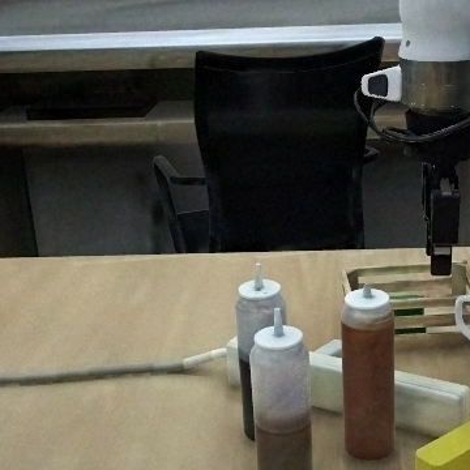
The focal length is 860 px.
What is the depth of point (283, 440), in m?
0.698
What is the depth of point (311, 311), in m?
1.094
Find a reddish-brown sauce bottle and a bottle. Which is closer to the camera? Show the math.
Reddish-brown sauce bottle: pixel (377, 415), depth ≈ 76.8 cm
Bottle: pixel (268, 372), depth ≈ 67.8 cm
Comparison: 67.8 < 76.8
Closer to the camera: bottle
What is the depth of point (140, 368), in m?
0.952
